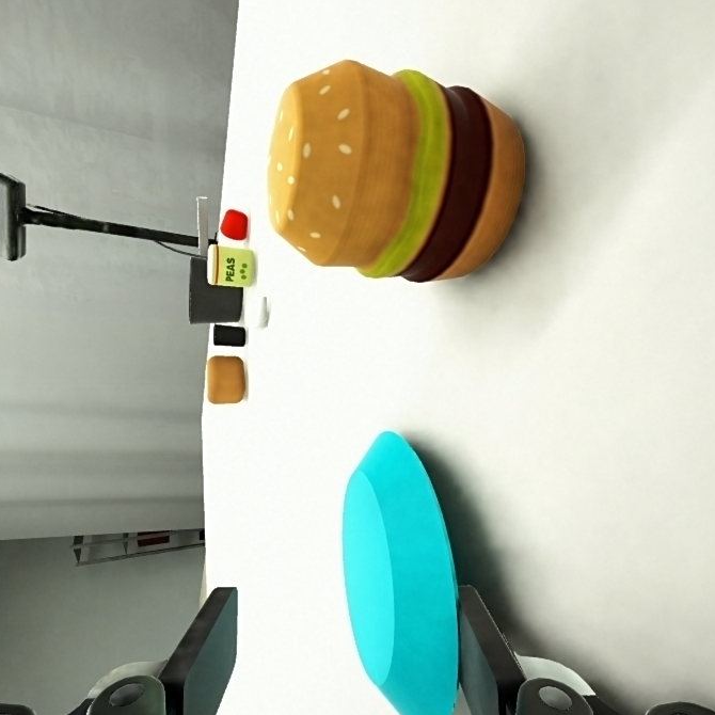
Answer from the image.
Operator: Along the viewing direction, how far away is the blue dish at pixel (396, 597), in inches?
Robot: Looks like 4.5 in.
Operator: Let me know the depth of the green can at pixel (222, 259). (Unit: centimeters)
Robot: The depth is 46.0 cm.
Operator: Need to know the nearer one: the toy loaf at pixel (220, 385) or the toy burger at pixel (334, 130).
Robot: Closer: the toy burger
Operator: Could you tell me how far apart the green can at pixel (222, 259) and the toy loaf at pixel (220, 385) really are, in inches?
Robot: Roughly 6.1 in in a straight line.
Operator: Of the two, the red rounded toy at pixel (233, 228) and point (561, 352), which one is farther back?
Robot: The farther one is the red rounded toy at pixel (233, 228).
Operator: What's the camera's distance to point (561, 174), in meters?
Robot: Approximately 0.097 m.
